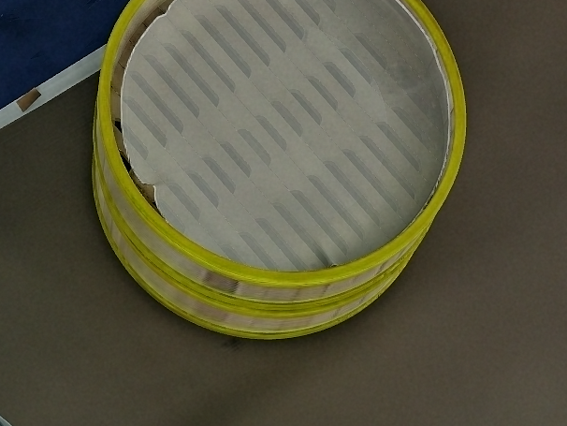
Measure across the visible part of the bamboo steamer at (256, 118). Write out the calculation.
Physical size ≈ 21.8 cm
Edges: (97, 94), (463, 149)
Size in the image = √((463 - 97)² + (149 - 94)²) = 370 px
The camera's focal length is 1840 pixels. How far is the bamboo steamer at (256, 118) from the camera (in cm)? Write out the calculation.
Depth = focal length · physical size / size in the image = 1840 · 21.8 / 370 = 108.4 cm
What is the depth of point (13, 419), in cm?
114.4
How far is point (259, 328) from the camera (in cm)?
115.2
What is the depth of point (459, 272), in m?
1.199
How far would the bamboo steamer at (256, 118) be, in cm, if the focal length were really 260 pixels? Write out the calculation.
Depth = focal length · physical size / size in the image = 260 · 21.8 / 370 = 15.3 cm
